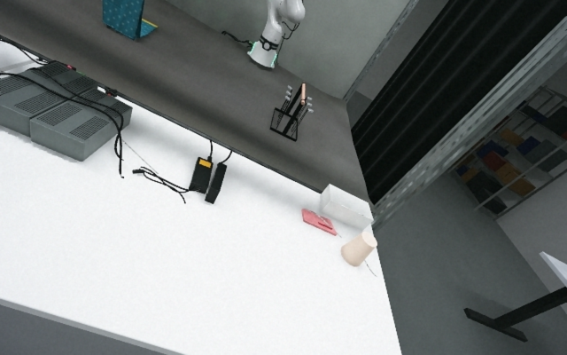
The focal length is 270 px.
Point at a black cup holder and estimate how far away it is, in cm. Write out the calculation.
Location: (285, 131)
Endpoints: (279, 134), (304, 91)
Size in the image = √((304 − 279)² + (134 − 91)²) = 50 px
Real size ≈ 21.1 cm
Depth = focal length × real size ÷ size in the image = 270 × 21.1 ÷ 50 = 113.9 cm
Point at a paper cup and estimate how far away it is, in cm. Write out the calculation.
Location: (365, 247)
Endpoints: (345, 261), (372, 234)
Size in the image = √((372 − 345)² + (261 − 234)²) = 38 px
Real size ≈ 11.2 cm
Depth = focal length × real size ÷ size in the image = 270 × 11.2 ÷ 38 = 79.6 cm
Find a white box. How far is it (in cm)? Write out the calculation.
Location: (355, 211)
Endpoints: (320, 195), (372, 221)
Size in the image = √((372 − 320)² + (221 − 195)²) = 58 px
Real size ≈ 20.1 cm
Depth = focal length × real size ÷ size in the image = 270 × 20.1 ÷ 58 = 93.6 cm
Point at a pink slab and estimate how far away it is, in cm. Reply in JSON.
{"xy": [317, 221], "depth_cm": 87.9}
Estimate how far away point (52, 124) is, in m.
0.596
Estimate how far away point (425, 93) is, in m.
1.244
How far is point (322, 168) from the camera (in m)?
1.161
